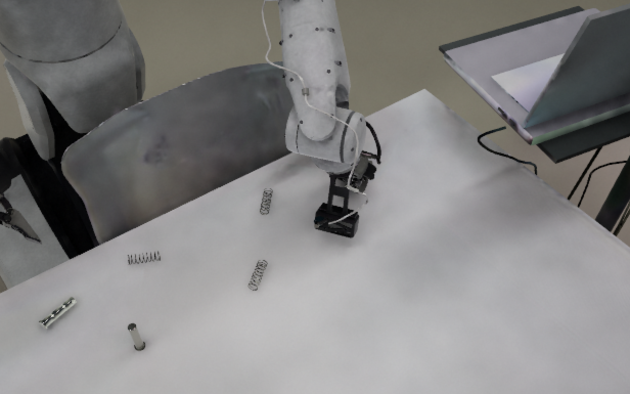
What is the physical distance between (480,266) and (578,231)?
19.5 cm

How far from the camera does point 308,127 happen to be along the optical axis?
0.838 meters

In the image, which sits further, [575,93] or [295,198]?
[295,198]

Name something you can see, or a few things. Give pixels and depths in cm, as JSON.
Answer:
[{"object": "laptop", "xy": [554, 94], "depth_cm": 94.0}, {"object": "silver metal pin", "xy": [62, 309], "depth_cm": 93.9}]

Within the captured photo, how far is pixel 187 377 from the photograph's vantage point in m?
0.883

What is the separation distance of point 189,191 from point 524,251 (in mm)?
588

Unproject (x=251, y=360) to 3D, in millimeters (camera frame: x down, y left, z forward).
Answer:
(236, 92, 900)

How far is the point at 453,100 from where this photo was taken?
7.953ft

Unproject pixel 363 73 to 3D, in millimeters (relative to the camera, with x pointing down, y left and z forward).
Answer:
(-503, -197, 2531)

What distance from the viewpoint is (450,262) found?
3.336ft

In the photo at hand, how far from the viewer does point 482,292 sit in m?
0.980

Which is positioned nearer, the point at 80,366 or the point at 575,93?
the point at 80,366

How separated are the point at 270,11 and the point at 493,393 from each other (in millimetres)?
2283

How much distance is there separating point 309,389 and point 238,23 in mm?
2173

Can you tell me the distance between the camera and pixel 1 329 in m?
0.929

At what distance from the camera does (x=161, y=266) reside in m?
1.006

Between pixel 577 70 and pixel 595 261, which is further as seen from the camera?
pixel 595 261

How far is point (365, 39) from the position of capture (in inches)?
105.64
